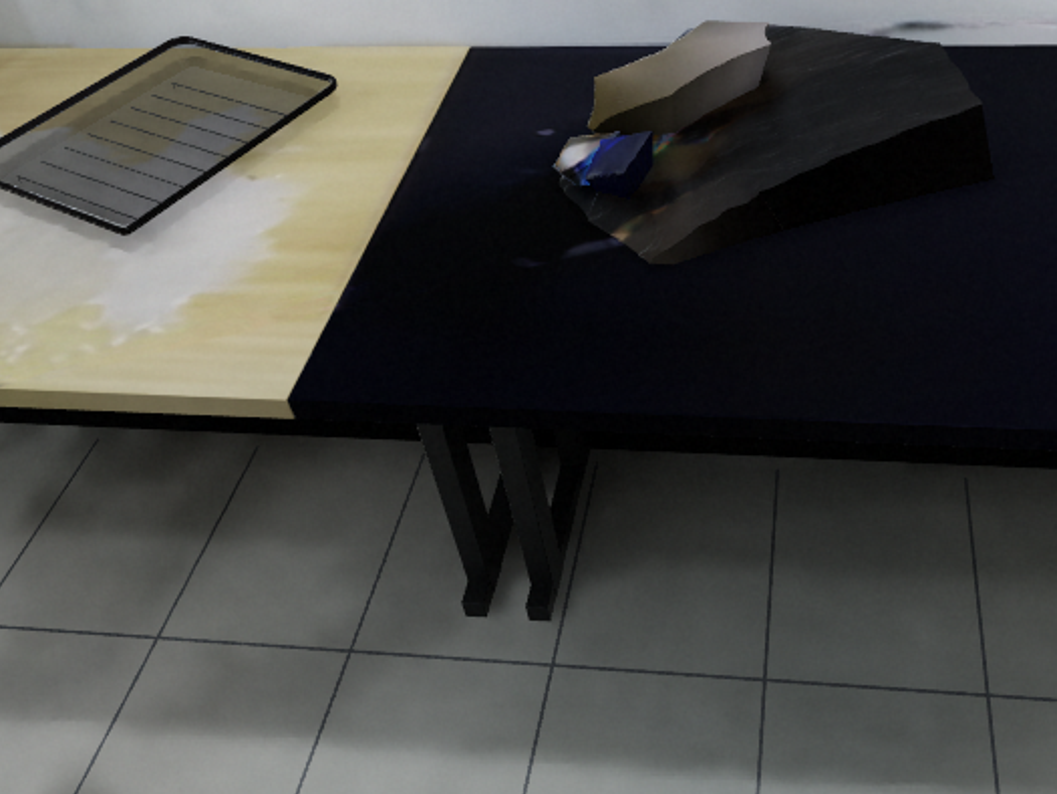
closer to viewer the black rimmed tray vs the beige-brown angular block near (x=697, y=79): beige-brown angular block
the dark angular slab near (x=909, y=107) depth (centimeters): 104
breadth of the beige-brown angular block near (x=697, y=79) (centimeters): 8
the beige-brown angular block near (x=697, y=79) max extent (centimeters): 19
